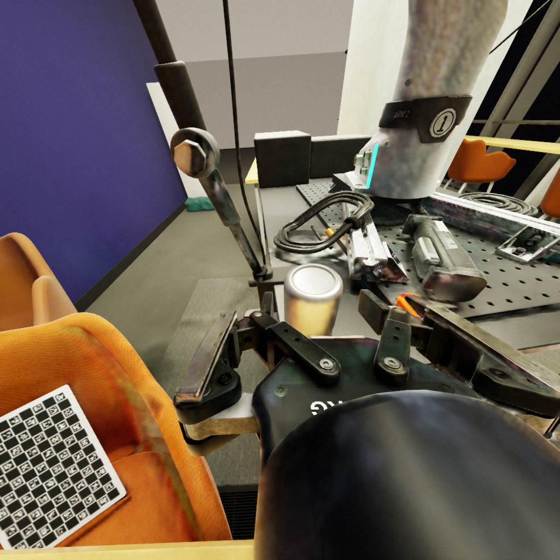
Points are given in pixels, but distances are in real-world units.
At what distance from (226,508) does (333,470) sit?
1092mm

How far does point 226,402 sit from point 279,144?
2.368ft

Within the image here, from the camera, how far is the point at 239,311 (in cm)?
139.4

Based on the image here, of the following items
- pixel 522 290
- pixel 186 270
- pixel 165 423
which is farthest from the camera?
pixel 186 270

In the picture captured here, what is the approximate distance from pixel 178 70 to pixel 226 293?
1491 millimetres

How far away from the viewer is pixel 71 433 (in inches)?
16.17

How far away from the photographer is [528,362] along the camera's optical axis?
69 millimetres

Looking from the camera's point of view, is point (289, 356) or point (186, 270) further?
point (186, 270)

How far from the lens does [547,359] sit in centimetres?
103.1

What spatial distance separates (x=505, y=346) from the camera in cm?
7.7

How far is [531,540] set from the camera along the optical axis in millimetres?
21

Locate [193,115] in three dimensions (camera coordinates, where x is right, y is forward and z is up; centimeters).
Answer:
(-7.6, 15.8, 14.5)

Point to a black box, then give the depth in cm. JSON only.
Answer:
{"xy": [289, 152], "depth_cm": 60.9}

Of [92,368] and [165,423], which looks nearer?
[165,423]

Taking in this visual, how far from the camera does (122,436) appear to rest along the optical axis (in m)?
0.499

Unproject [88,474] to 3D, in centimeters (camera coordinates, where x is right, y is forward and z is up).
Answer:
(-44.0, 41.2, -44.8)

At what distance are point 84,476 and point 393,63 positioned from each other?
2.185 meters

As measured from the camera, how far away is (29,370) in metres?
0.389
